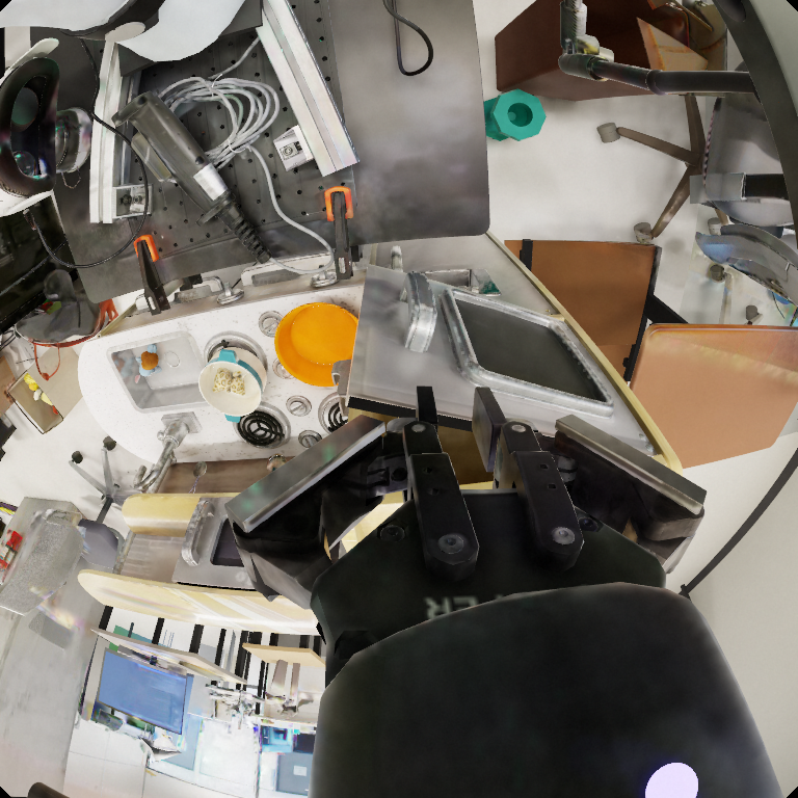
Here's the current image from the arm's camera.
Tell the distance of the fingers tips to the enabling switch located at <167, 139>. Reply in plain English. 38.9 cm away.
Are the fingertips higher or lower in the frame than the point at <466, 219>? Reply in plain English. The fingertips are lower in the frame.
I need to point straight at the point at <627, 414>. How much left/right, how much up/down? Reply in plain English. That's 18.6 cm right and 7.0 cm down.
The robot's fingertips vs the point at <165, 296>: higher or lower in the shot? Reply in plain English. The robot's fingertips are lower in the shot.
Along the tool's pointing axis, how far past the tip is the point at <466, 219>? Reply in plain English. 31.0 cm from the fingertips.
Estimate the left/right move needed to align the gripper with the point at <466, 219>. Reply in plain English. Maybe 5.1 cm right.
